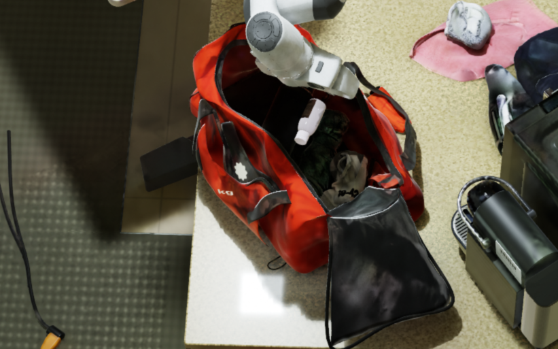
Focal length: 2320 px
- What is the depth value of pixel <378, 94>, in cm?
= 458
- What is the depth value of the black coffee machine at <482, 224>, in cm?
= 421
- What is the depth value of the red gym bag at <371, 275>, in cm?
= 425
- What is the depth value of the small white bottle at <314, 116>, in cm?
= 449
